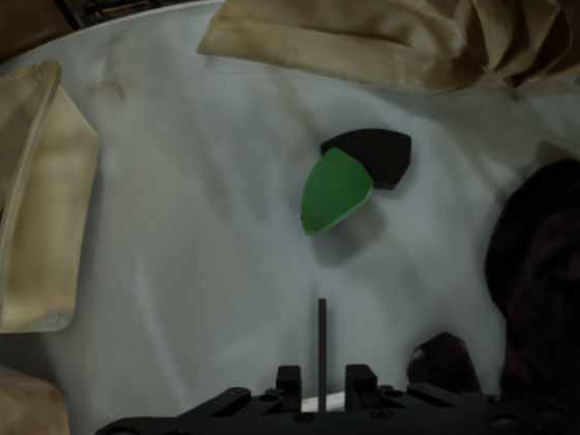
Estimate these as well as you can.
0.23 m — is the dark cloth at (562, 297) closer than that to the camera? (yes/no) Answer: Yes.
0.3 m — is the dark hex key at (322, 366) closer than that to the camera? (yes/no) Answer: Yes.
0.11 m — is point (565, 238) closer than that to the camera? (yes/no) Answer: No.
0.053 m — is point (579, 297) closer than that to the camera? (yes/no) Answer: No.
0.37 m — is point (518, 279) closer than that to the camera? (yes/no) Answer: Yes.
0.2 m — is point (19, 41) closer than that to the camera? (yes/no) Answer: No.
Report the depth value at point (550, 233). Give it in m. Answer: 0.158 m.
